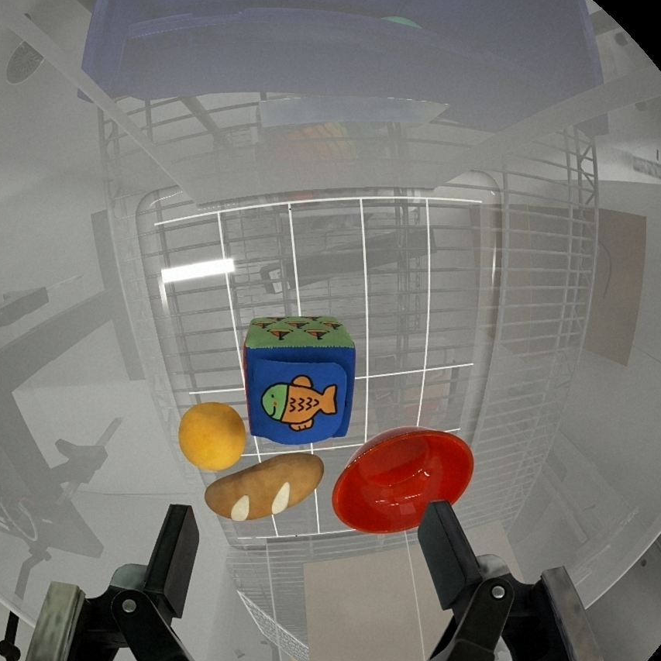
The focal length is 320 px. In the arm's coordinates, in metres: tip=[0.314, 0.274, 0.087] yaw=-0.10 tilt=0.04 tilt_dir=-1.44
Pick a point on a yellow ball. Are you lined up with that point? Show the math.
Yellow ball: at (223, 428)
Going straight down, the gripper lands at: (299, 378)
Gap right in the image ≈ -0.064 m
Gap up in the image ≈ -0.070 m
Image right, in the arm's axes = (cos(yaw), sin(yaw)) = (cos(-0.10), sin(-0.10)) = (0.995, -0.100)
Image up, in the arm's axes = (-sin(yaw), cos(yaw)) = (0.100, 0.995)
Move = gap right × image right + gap up × image up = -0.064 × (0.995, -0.100) + (-0.070) × (0.100, 0.995) = (-0.071, -0.063) m
New position = tip + move = (0.314, 0.274) + (-0.071, -0.063) = (0.243, 0.211) m
Distance to move = √((-0.071)² + (-0.063)²) = 0.095 m
Lined up (within 0.02 m)? 0.095 ≥ 0.02, so no
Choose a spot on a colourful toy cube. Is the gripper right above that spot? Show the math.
Colourful toy cube: at (313, 356)
Going straight down, the gripper lands at: (299, 378)
Gap right in the image ≈ 0.009 m
Gap up in the image ≈ 0.012 m
Image right, in the arm's axes = (cos(yaw), sin(yaw)) = (cos(-0.10), sin(-0.10)) = (0.995, -0.100)
Image up, in the arm's axes = (-sin(yaw), cos(yaw)) = (0.100, 0.995)
Move = gap right × image right + gap up × image up = 0.009 × (0.995, -0.100) + 0.012 × (0.100, 0.995) = (0.010, 0.011) m
New position = tip + move = (0.314, 0.274) + (0.010, 0.011) = (0.324, 0.285) m
Distance to move = √(0.010² + 0.011²) = 0.015 m
Lined up (within 0.02 m)? 0.015 < 0.02, so yes
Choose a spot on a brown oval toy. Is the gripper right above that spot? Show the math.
Brown oval toy: at (264, 491)
Going straight down, the gripper lands at: (299, 378)
Gap right in the image ≈ -0.031 m
Gap up in the image ≈ -0.149 m
Image right, in the arm's axes = (cos(yaw), sin(yaw)) = (cos(-0.10), sin(-0.10)) = (0.995, -0.100)
Image up, in the arm's axes = (-sin(yaw), cos(yaw)) = (0.100, 0.995)
Move = gap right × image right + gap up × image up = -0.031 × (0.995, -0.100) + (-0.149) × (0.100, 0.995) = (-0.046, -0.145) m
New position = tip + move = (0.314, 0.274) + (-0.046, -0.145) = (0.268, 0.129) m
Distance to move = √((-0.046)² + (-0.145)²) = 0.152 m
Lined up (within 0.02 m)? 0.152 ≥ 0.02, so no
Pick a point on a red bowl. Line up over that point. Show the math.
Red bowl: at (374, 487)
Going straight down, the gripper lands at: (299, 378)
Gap right in the image ≈ 0.099 m
Gap up in the image ≈ -0.197 m
Image right, in the arm's axes = (cos(yaw), sin(yaw)) = (cos(-0.10), sin(-0.10)) = (0.995, -0.100)
Image up, in the arm's axes = (-sin(yaw), cos(yaw)) = (0.100, 0.995)
Move = gap right × image right + gap up × image up = 0.099 × (0.995, -0.100) + (-0.197) × (0.100, 0.995) = (0.079, -0.206) m
New position = tip + move = (0.314, 0.274) + (0.079, -0.206) = (0.393, 0.068) m
Distance to move = √(0.079² + (-0.206)²) = 0.221 m
Lined up to begin with (within 0.02 m)? 0.221 ≥ 0.02, so no
